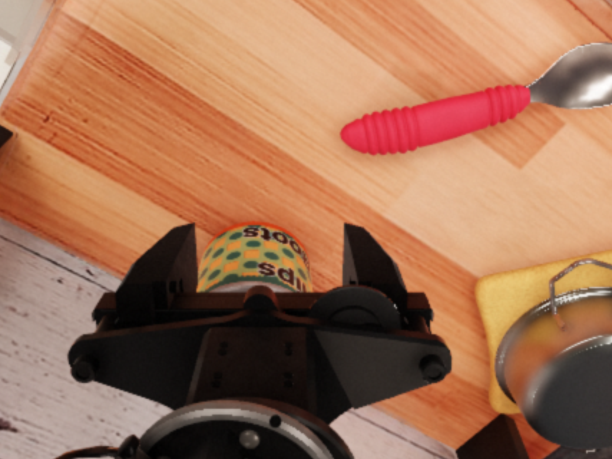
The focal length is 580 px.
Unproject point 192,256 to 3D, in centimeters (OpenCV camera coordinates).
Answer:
(-4.1, 0.9, 21.1)

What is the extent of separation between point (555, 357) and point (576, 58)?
152mm

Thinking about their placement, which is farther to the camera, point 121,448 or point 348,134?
point 348,134

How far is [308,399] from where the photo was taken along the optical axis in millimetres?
127

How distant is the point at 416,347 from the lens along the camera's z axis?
157 millimetres

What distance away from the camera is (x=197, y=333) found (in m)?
0.15

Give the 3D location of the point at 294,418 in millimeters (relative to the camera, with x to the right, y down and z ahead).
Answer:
(-2, 35, 109)

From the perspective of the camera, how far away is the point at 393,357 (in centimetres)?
15.8

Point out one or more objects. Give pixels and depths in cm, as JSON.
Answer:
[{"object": "spoon", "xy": [588, 62], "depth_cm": 26.7}, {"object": "metal pot", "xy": [562, 377], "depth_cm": 31.3}]

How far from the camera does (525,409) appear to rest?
32.8cm

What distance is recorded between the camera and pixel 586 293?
32.1 cm

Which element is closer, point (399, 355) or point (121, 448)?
point (121, 448)

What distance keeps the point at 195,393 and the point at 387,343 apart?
5.4 centimetres

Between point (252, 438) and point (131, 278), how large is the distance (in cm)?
7.9

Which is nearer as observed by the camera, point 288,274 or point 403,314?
point 403,314

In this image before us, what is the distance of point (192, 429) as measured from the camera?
10.7 centimetres

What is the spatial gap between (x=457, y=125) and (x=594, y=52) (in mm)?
70

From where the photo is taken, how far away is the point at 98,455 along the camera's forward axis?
4.93 inches
